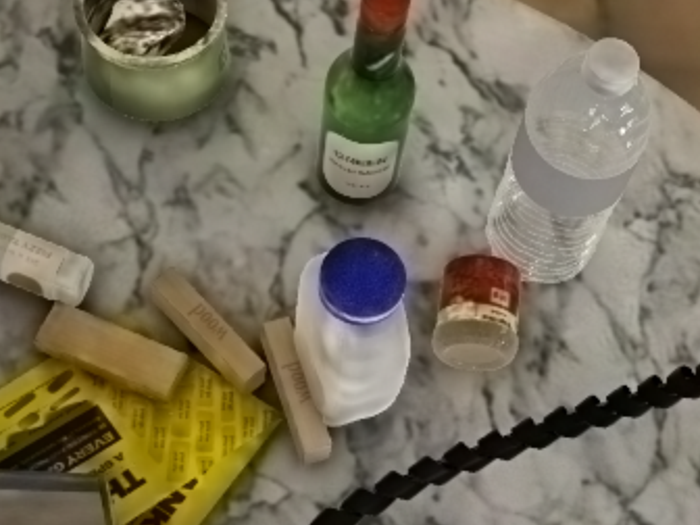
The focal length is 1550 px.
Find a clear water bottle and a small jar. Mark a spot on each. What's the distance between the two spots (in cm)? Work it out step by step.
Clear water bottle: pixel (578, 165), depth ≈ 76.4 cm
Small jar: pixel (494, 298), depth ≈ 83.7 cm
Difference across the image ≈ 7.9 cm
Depth difference = 83.7 - 76.4 = 7.3 cm
Distance = √(difference across the image² + depth difference²) = √(7.9² + 7.3²) = 10.8 cm
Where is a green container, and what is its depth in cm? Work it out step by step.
Pixel: (128, 30)
Edges: (81, 36), (224, 27)
Size in the image = √((224 - 81)² + (36 - 27)²) = 143 px
True size ≈ 7.6 cm
Depth = focal length · true size / size in the image = 1550 · 7.6 / 143 = 82.4 cm
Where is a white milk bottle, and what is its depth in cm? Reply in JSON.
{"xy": [346, 351], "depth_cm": 74.2}
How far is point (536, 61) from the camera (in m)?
0.96
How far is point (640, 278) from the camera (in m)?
0.91
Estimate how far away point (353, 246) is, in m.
0.73
